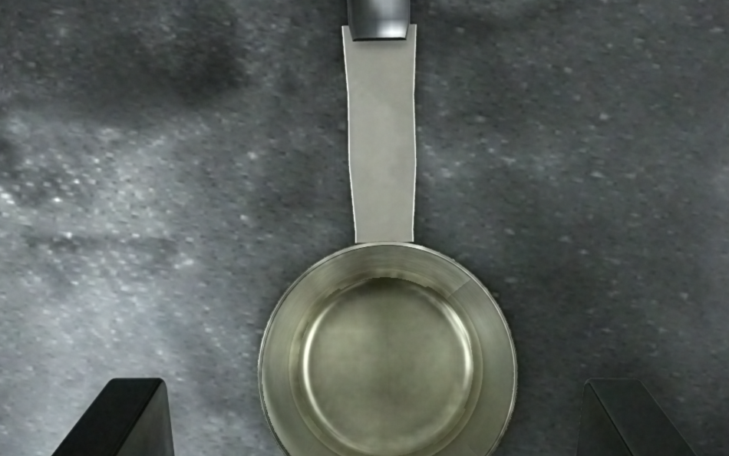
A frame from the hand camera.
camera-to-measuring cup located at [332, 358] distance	0.125 m
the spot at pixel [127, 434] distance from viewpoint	0.071 m
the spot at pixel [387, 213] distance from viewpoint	0.104 m
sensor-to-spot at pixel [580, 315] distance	0.130 m
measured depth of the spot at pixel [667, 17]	0.124 m
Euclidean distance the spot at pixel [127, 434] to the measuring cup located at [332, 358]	0.057 m
